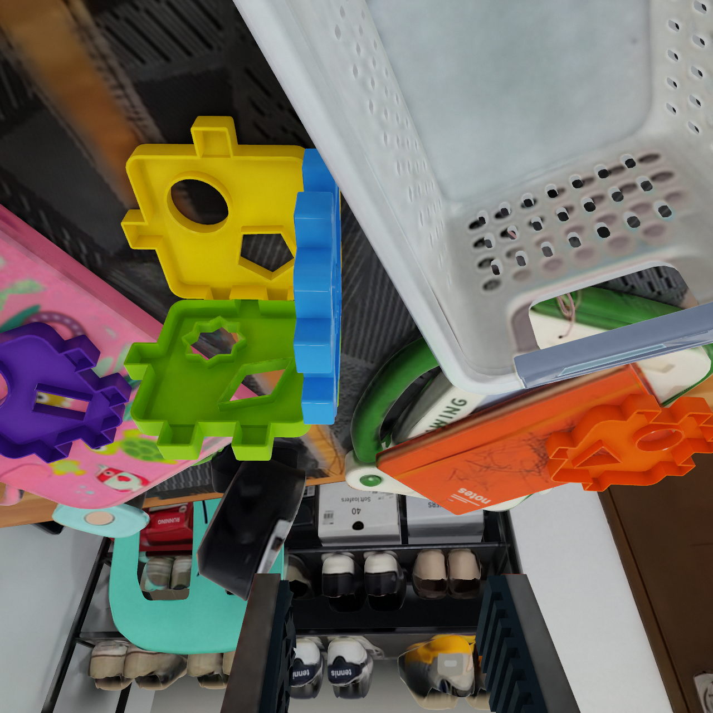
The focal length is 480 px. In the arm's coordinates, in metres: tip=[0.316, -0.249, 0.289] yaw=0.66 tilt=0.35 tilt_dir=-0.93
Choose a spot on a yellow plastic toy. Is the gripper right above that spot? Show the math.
Yellow plastic toy: at (273, 190)
Spot straight below the gripper: (374, 167)
Gap right in the image: about -0.055 m
Gap up in the image: about -0.012 m
Image right, in the arm's axes = (cos(yaw), sin(yaw)) = (cos(0.66), sin(0.66)) = (0.790, 0.613)
Image up, in the arm's axes = (-sin(yaw), cos(yaw)) = (-0.613, 0.790)
Move = gap right * image right + gap up * image up = -0.055 * (0.790, 0.613) + (-0.012) * (-0.613, 0.790) = (-0.036, -0.043) m
New position = tip + move = (0.316, -0.249) + (-0.036, -0.043) = (0.280, -0.292) m
Distance to move = sqrt((-0.036)^2 + (-0.043)^2) = 0.056 m
Lined up (within 0.02 m)? 0.056 >= 0.02, so no
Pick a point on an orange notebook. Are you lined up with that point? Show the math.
Orange notebook: at (479, 446)
Spot straight below the gripper: (374, 167)
Gap right in the image: about 0.090 m
Gap up in the image: about -0.213 m
Image right, in the arm's axes = (cos(yaw), sin(yaw)) = (cos(0.66), sin(0.66)) = (0.790, 0.613)
Image up, in the arm's axes = (-sin(yaw), cos(yaw)) = (-0.613, 0.790)
Move = gap right * image right + gap up * image up = 0.090 * (0.790, 0.613) + (-0.213) * (-0.613, 0.790) = (0.202, -0.113) m
New position = tip + move = (0.316, -0.249) + (0.202, -0.113) = (0.518, -0.362) m
Distance to move = sqrt(0.202^2 + (-0.113)^2) = 0.231 m
Lined up (within 0.02 m)? 0.231 >= 0.02, so no
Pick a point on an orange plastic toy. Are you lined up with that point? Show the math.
Orange plastic toy: at (607, 419)
Spot straight below the gripper: (374, 167)
Gap right in the image: about 0.165 m
Gap up in the image: about -0.154 m
Image right, in the arm's axes = (cos(yaw), sin(yaw)) = (cos(0.66), sin(0.66)) = (0.790, 0.613)
Image up, in the arm's axes = (-sin(yaw), cos(yaw)) = (-0.613, 0.790)
Move = gap right * image right + gap up * image up = 0.165 * (0.790, 0.613) + (-0.154) * (-0.613, 0.790) = (0.225, -0.021) m
New position = tip + move = (0.316, -0.249) + (0.225, -0.021) = (0.541, -0.270) m
Distance to move = sqrt(0.225^2 + (-0.021)^2) = 0.226 m
Lined up (within 0.02 m)? 0.226 >= 0.02, so no
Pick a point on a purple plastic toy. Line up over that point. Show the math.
Purple plastic toy: at (28, 357)
Spot straight below the gripper: (374, 167)
Gap right in the image: about -0.223 m
Gap up in the image: about -0.110 m
Image right, in the arm's axes = (cos(yaw), sin(yaw)) = (cos(0.66), sin(0.66)) = (0.790, 0.613)
Image up, in the arm's axes = (-sin(yaw), cos(yaw)) = (-0.613, 0.790)
Move = gap right * image right + gap up * image up = -0.223 * (0.790, 0.613) + (-0.110) * (-0.613, 0.790) = (-0.109, -0.224) m
New position = tip + move = (0.316, -0.249) + (-0.109, -0.224) = (0.207, -0.473) m
Distance to move = sqrt((-0.109)^2 + (-0.224)^2) = 0.249 m
Lined up already (within 0.02 m)? 0.249 >= 0.02, so no
